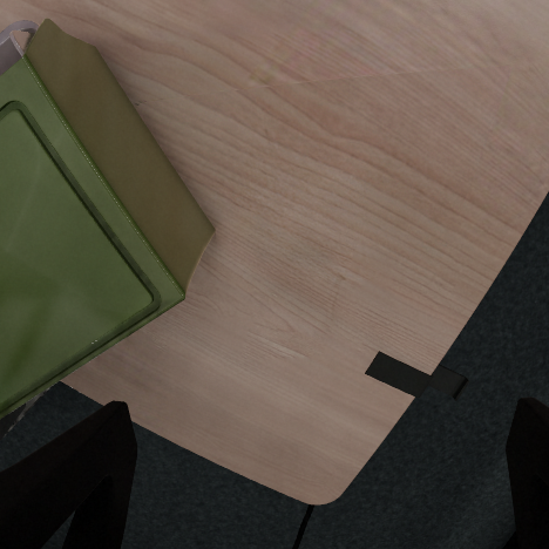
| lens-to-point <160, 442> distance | 43.9in. |
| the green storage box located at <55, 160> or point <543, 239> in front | The green storage box located at <55, 160>. |
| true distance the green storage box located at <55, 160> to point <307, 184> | 6.7in. |
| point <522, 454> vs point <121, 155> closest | Point <522, 454>. |
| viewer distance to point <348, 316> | 15.0in. |
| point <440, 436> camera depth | 43.9in. |
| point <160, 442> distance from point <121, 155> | 37.2in. |
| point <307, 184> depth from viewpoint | 14.0in. |
